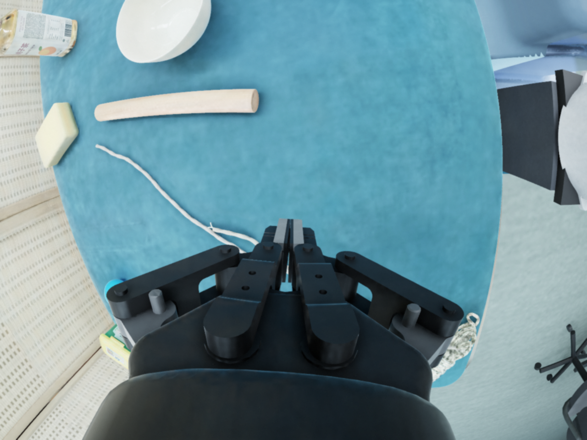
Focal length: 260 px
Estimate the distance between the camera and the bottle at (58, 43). 232mm
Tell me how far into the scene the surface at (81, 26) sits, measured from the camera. 253mm
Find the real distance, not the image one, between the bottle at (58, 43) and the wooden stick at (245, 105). 366mm
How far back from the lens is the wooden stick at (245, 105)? 243mm
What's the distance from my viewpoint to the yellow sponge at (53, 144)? 299mm
